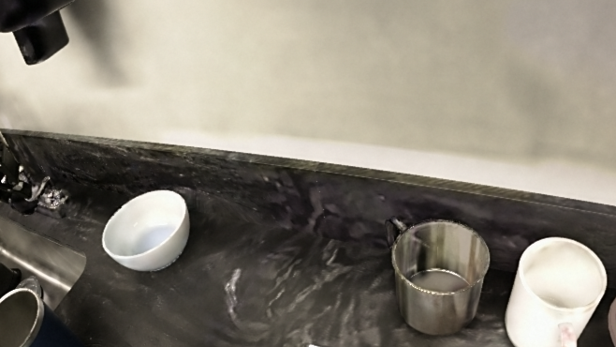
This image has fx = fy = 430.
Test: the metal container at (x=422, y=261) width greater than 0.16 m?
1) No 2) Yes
1
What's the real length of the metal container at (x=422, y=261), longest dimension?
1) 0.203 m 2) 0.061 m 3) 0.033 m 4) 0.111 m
4
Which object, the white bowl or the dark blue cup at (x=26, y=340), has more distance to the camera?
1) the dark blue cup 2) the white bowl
2
